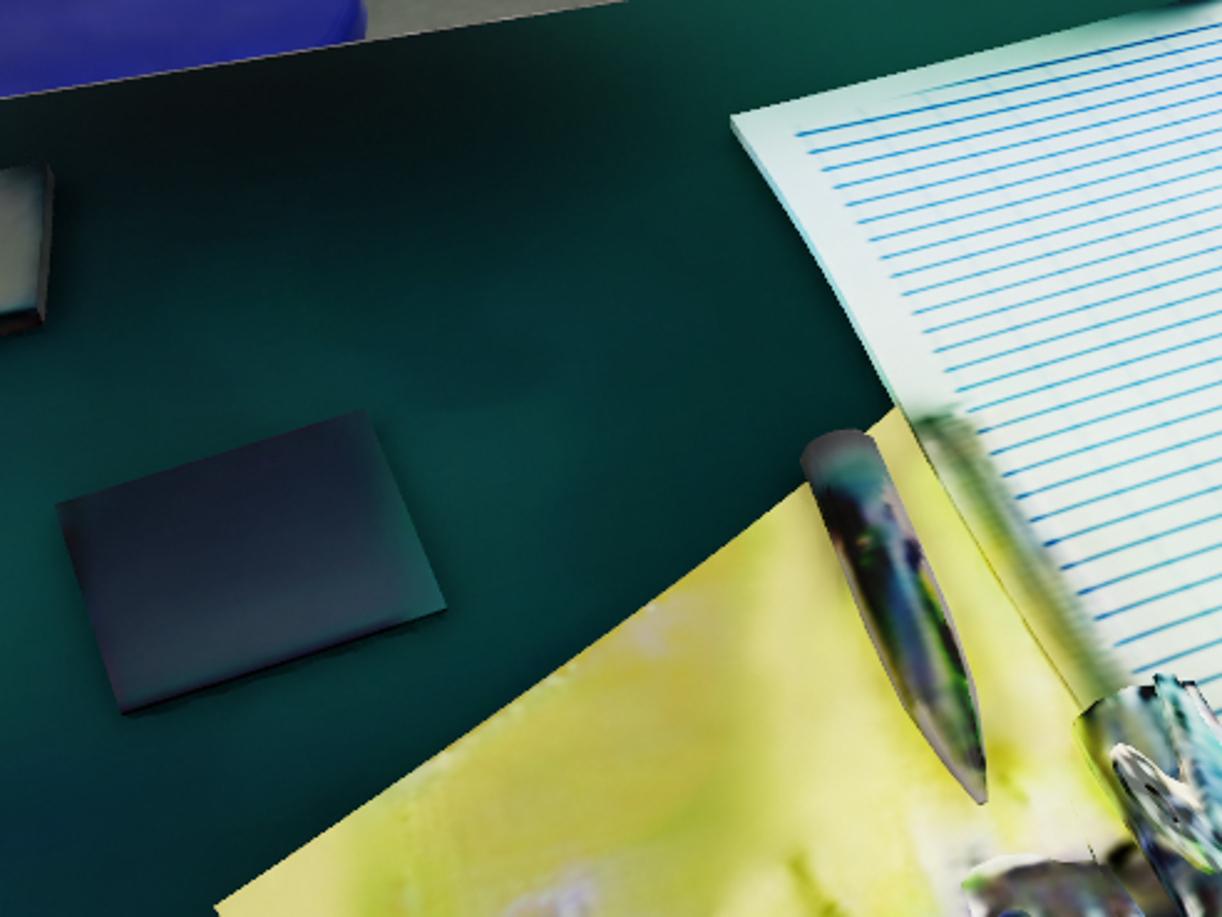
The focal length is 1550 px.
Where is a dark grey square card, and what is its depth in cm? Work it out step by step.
Location: (177, 610)
Edges: (87, 610), (407, 509)
Apparent span = sqrt((407 - 87)^2 + (610 - 509)^2) = 336 px
Physical span: about 5.7 cm
Depth = focal length * physical span / apparent span = 1550 * 5.7 / 336 = 26.3 cm
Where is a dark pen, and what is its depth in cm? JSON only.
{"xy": [947, 714], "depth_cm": 22.8}
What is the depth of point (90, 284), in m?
0.331
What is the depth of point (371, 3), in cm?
188.3
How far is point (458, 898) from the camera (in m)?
0.221
